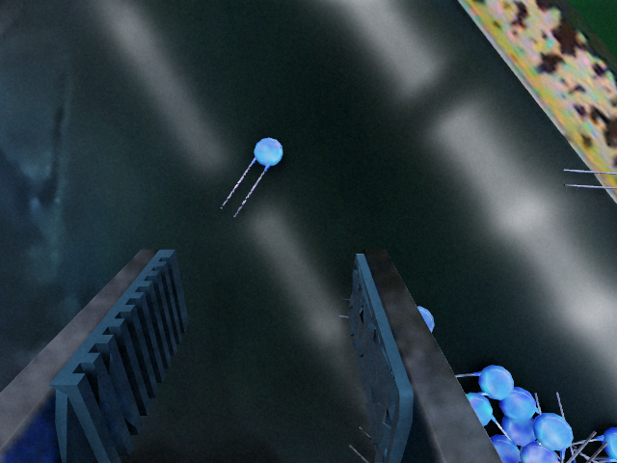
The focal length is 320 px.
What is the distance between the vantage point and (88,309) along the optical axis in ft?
0.198

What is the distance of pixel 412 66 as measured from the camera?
6.08 inches

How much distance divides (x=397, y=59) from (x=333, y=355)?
5.46 inches

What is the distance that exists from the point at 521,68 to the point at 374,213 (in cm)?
9.9

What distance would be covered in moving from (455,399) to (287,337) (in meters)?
0.098

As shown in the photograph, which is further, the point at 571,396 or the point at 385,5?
the point at 385,5

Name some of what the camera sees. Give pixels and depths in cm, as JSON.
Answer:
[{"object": "loose blue component", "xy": [265, 147], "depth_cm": 14.2}]

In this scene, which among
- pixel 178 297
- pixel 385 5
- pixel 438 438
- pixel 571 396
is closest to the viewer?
pixel 438 438

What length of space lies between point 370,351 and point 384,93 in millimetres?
128

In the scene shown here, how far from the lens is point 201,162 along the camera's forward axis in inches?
5.72

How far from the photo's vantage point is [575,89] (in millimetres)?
153

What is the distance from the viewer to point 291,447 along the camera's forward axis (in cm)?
12.9

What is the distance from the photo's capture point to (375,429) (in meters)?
0.060

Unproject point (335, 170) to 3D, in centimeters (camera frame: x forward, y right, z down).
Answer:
(14.6, 1.2, -2.8)

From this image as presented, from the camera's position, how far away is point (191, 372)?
13.2 centimetres

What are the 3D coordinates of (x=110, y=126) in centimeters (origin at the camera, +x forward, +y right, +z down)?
(14.7, -9.2, -4.8)

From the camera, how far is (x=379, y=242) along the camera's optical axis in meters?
0.142

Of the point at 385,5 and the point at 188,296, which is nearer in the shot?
the point at 188,296
